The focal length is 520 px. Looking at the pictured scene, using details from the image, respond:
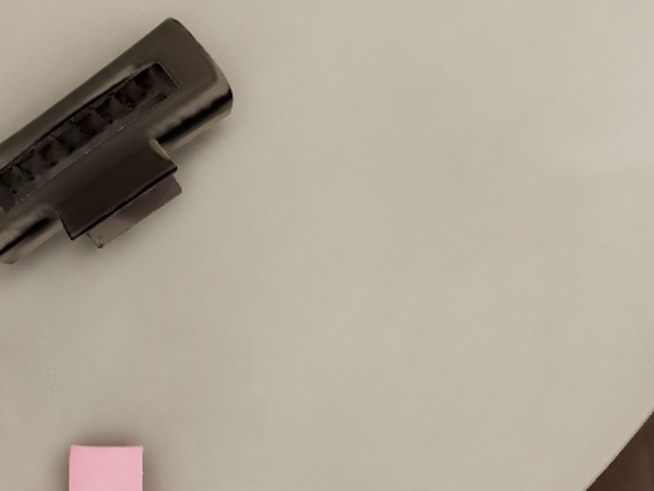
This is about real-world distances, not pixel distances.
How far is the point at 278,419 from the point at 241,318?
0.143 feet

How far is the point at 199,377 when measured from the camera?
19.0 centimetres

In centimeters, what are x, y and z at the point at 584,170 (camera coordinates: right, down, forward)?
(13.1, -4.1, 24.4)

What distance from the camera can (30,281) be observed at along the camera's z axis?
17.3 cm

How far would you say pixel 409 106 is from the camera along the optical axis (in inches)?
8.55

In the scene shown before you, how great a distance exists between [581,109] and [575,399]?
143 millimetres

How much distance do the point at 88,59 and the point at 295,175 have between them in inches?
3.67

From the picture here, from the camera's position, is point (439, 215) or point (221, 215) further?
point (439, 215)

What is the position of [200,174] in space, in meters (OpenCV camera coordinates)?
(-0.047, -0.027, 0.192)

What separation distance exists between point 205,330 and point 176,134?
0.074m

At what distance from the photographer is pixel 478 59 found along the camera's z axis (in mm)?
228

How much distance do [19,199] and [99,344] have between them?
0.213 feet

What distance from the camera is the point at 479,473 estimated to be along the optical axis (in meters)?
0.224

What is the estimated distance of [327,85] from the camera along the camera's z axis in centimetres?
20.8

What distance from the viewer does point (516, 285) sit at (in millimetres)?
229

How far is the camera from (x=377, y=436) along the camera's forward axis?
209 millimetres

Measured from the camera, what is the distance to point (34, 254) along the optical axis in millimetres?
174

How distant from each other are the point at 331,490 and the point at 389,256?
0.100 metres

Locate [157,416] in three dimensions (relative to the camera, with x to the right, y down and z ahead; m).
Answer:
(-0.064, 0.066, 0.185)
